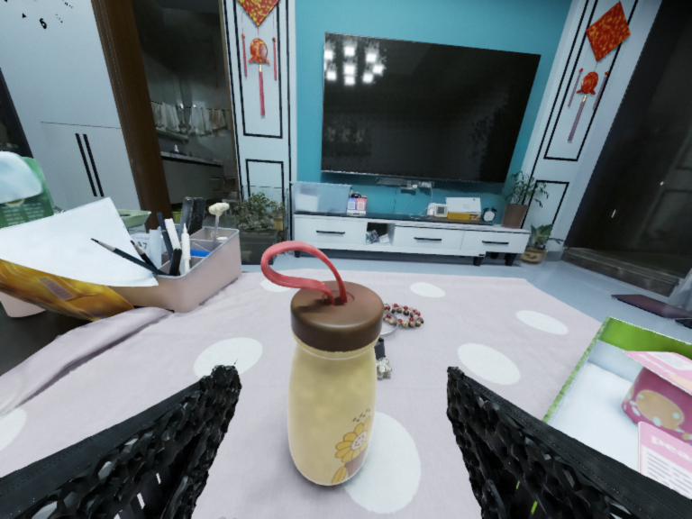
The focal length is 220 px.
Along the camera's viewing axis, pixel (99, 298) is eleven inches out.
Along the camera's viewing axis, the yellow drinking bottle at pixel (314, 400) is five inches out.
Along the camera's viewing axis, the dark pencil at pixel (150, 268) is twelve inches out.
Along the camera's viewing axis, pixel (357, 452) is six inches out.
Along the camera's viewing axis, pixel (546, 379) is eleven inches out.
Along the camera's viewing axis, pixel (348, 310) is five inches out.
